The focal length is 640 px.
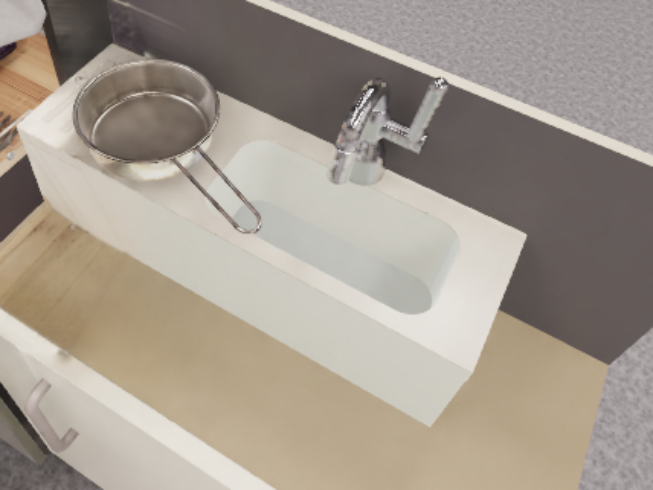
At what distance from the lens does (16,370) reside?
0.52m

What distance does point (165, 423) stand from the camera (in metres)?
0.43

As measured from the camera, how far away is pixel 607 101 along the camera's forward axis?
1.31 metres

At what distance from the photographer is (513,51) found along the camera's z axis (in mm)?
1365

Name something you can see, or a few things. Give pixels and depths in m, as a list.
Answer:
- silver metal vessel (138, 133): 0.438 m

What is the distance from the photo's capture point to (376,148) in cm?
41.7
